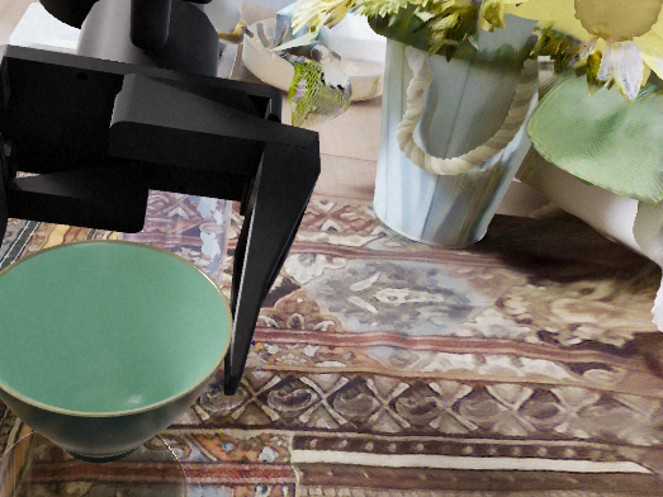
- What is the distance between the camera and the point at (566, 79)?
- 21 inches.
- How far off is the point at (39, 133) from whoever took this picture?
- 12 inches.
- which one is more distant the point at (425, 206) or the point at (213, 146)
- The point at (425, 206).
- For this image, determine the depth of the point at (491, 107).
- 23 inches.
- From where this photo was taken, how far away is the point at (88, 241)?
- 11 inches.
